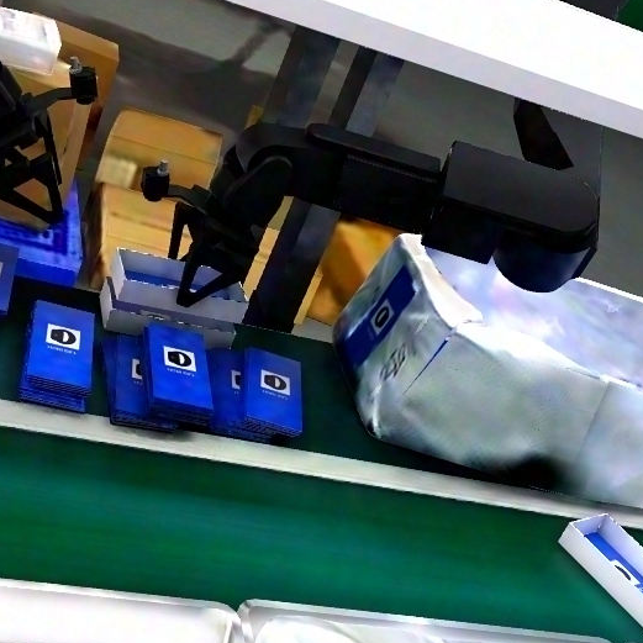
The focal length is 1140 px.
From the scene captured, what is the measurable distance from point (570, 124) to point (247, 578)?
0.614 meters

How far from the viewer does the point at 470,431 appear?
1256 millimetres

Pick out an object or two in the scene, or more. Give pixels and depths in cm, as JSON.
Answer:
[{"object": "plastic bin", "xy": [79, 625], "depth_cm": 81.9}, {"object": "white tray", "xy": [235, 315], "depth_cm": 127.1}]

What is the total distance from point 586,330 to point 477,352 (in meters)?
0.413

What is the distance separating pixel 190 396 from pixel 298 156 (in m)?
0.275

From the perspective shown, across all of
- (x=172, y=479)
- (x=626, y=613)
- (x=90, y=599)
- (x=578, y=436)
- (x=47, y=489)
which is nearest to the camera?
(x=90, y=599)

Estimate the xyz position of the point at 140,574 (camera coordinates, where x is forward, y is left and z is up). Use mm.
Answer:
(946, 148, -206)

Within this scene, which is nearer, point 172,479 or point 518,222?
point 172,479

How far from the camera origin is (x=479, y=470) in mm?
1284

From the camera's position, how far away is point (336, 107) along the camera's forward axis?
1.568m

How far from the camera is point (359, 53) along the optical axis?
5.016 feet

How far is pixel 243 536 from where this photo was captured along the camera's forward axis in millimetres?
1036

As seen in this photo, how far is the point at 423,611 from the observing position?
1.043 m

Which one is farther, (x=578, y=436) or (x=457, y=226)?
(x=578, y=436)

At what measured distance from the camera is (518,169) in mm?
1188

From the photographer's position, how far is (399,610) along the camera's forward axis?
1031 mm

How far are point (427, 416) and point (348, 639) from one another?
0.423 meters

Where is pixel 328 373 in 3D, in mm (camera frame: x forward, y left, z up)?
(1342, -9, -61)
